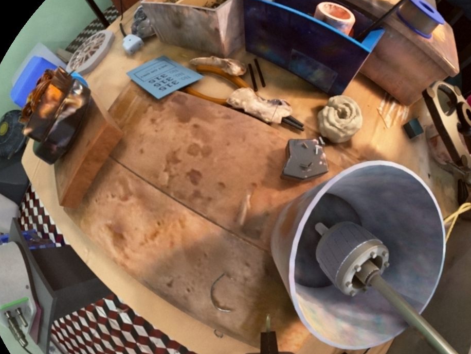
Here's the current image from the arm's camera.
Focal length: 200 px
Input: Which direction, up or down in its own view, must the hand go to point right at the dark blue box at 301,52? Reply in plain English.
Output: Shift up, then it points at the dark blue box at 301,52.
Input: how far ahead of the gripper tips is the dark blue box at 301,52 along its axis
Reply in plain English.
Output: About 0.2 inches.
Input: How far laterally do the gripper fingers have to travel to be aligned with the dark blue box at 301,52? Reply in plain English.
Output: About 1.6 inches right, I think.
